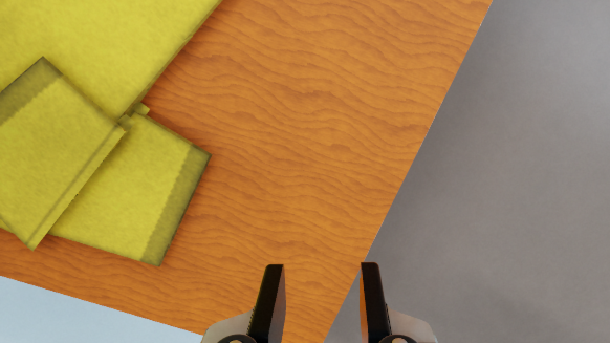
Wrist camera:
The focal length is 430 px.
Query: Could you estimate how far the spot at column 180, row 43 is from the fingertips of the gripper?
Result: 16.5 centimeters.
Query: left/right + up/down from the tool axis to the spot at column 99, row 8
Result: 12.5 centimeters to the left; 9.5 centimeters up.
Query: State the lateral offset of the spot at column 589, row 56 with respect to the gripper tips.
Result: 21.9 centimeters to the right.
Query: What's the gripper-frame vertical offset between the gripper's line and the spot at column 589, row 56?
Result: 5.9 centimeters up.
